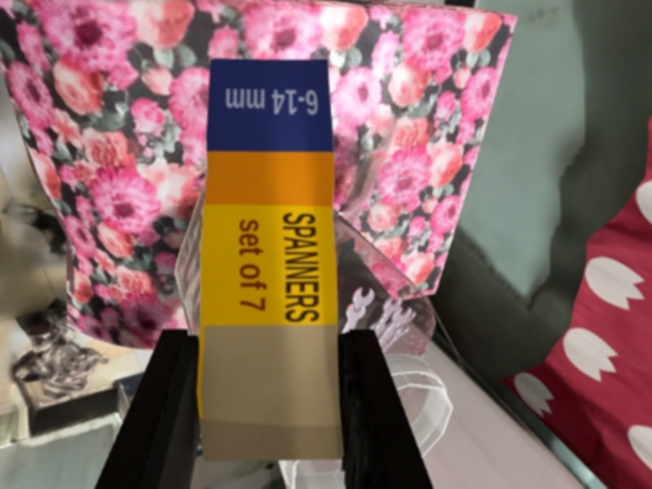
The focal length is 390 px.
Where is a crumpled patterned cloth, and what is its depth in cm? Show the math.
Position in the image: (46, 367)
Edge pixels: (14, 378), (74, 335)
Span in pixels = √((74 - 14)² + (378 - 335)²) = 74 px
Real span ≈ 20.0 cm
Distance from the camera = focal length × real span / span in pixels = 390 × 20.0 / 74 = 105.4 cm
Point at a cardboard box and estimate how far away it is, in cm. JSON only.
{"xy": [269, 417], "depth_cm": 9.5}
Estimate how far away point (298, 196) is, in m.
0.11
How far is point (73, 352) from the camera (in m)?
1.11
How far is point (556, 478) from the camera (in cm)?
68.6
